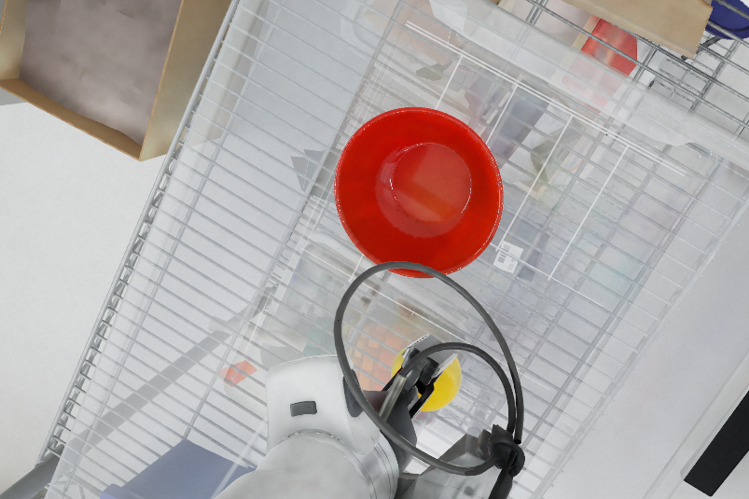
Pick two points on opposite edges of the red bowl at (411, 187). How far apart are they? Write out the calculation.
Actual size ~ 15.8 cm
Opposite edges: (334, 176), (503, 201)
Apparent size = sqrt((503 - 334)**2 + (201 - 176)**2) = 171 px
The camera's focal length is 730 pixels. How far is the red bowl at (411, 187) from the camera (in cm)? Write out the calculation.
Distance = focal length * actual size / apparent size = 730 * 15.8 / 171 = 67.5 cm
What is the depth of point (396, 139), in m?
0.70
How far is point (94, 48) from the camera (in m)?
1.27
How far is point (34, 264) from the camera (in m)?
1.70
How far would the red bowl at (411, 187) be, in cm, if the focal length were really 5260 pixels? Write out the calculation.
Distance = focal length * actual size / apparent size = 5260 * 15.8 / 171 = 486.0 cm
